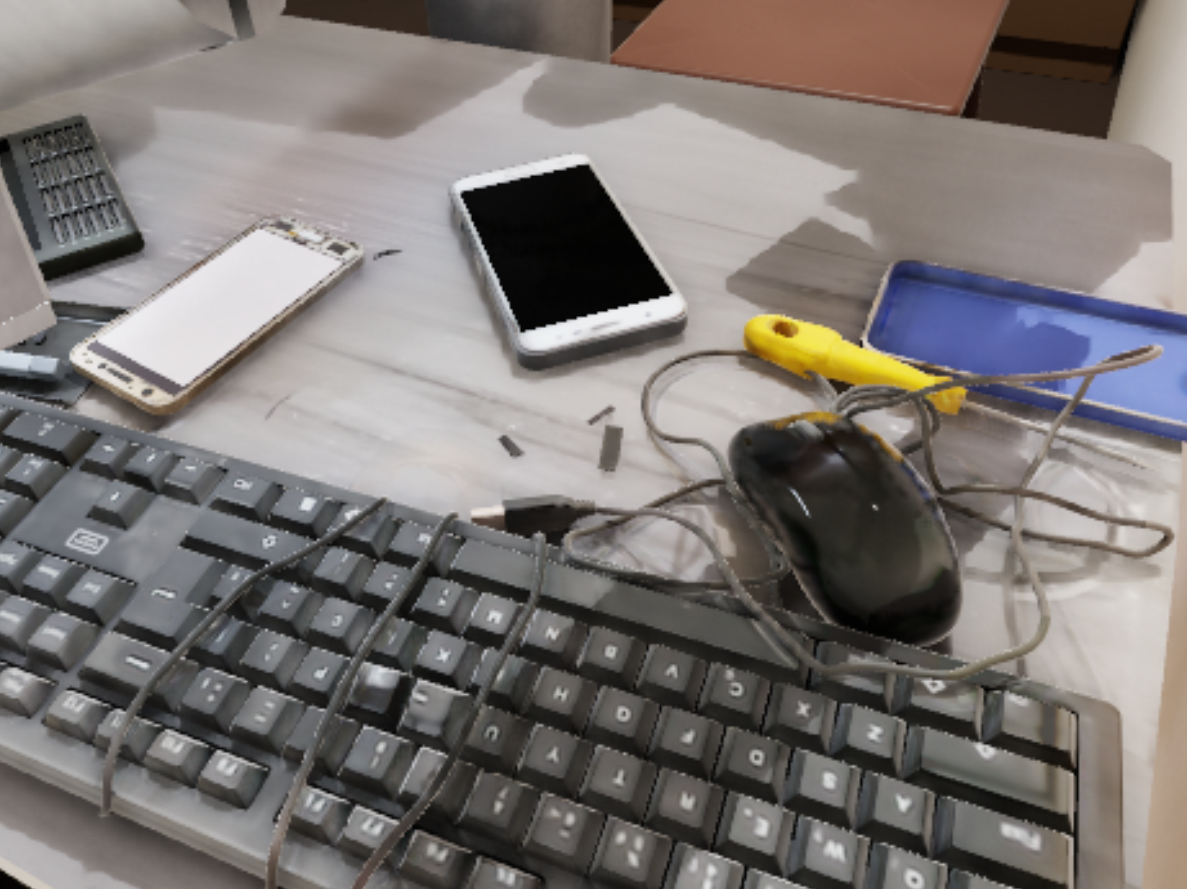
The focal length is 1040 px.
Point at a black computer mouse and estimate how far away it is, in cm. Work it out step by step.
Position in the image: (804, 477)
Edges: (788, 416), (933, 643)
Size in the image = √((933 − 788)² + (643 − 416)²) = 269 px
Physical size ≈ 9.3 cm
Distance = focal length × physical size ÷ size in the image = 1040 × 9.3 ÷ 269 = 36.0 cm
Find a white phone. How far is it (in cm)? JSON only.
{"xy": [534, 215], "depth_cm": 51.8}
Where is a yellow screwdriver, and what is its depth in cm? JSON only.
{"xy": [773, 344], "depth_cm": 42.9}
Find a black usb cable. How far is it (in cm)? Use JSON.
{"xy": [554, 519], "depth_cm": 37.5}
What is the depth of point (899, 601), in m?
0.311
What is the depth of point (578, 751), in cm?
29.0
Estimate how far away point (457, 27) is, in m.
0.840
